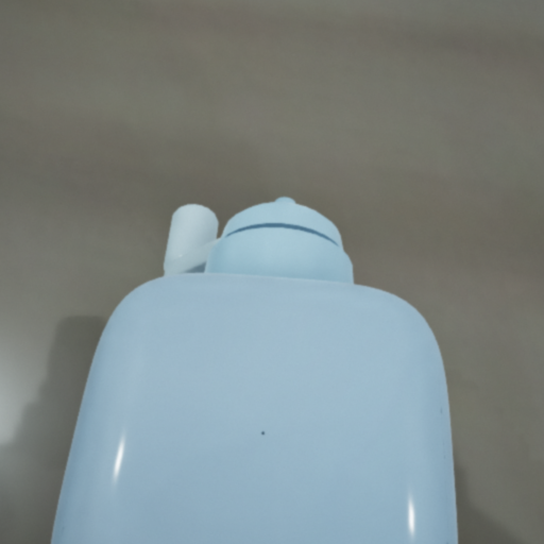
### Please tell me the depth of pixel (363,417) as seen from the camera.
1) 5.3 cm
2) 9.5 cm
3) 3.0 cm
2)

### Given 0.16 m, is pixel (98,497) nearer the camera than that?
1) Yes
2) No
1)

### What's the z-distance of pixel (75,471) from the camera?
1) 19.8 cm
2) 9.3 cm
2)

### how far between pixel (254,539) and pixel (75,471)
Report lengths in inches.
1.0 in

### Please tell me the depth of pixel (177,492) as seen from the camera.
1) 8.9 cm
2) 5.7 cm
1)

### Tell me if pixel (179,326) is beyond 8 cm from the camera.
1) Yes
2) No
1)

